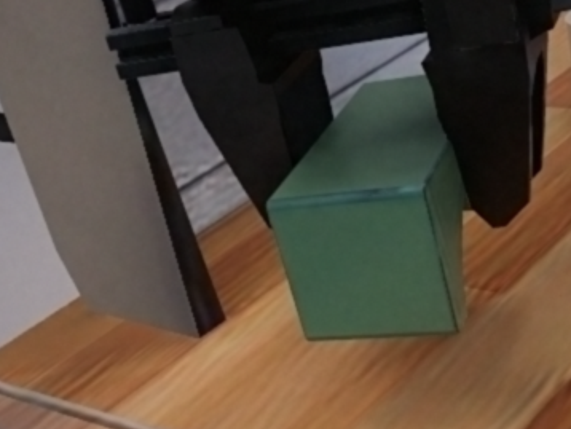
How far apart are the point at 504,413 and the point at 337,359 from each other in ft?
0.153

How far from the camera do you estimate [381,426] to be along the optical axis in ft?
0.750

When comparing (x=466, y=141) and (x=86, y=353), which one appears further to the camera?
(x=86, y=353)

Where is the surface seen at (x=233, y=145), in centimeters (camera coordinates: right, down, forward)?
(-1.0, -1.3, 21.9)

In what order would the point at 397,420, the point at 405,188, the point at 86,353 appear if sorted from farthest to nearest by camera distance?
1. the point at 86,353
2. the point at 397,420
3. the point at 405,188

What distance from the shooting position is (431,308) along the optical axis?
0.200 meters

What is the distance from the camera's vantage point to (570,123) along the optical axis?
1.133 feet

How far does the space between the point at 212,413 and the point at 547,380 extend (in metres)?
0.072

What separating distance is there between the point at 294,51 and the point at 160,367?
95mm

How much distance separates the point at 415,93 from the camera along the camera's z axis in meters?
0.235

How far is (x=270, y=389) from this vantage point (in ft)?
0.827

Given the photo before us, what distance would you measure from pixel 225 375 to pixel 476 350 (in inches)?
2.26

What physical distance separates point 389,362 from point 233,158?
6.1cm

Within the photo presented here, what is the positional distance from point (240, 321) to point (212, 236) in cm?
5.7

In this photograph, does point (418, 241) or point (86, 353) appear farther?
point (86, 353)

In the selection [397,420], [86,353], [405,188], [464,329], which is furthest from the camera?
[86,353]

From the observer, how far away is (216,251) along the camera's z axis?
327 millimetres

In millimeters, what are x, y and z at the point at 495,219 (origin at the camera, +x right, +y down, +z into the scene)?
(39, 1, 214)

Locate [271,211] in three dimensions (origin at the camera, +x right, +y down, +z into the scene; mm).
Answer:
(-2, -1, 202)

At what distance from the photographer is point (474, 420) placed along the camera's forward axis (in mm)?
223

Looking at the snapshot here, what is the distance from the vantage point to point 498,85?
0.646ft

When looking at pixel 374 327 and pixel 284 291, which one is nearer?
pixel 374 327

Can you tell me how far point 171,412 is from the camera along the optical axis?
0.834 feet
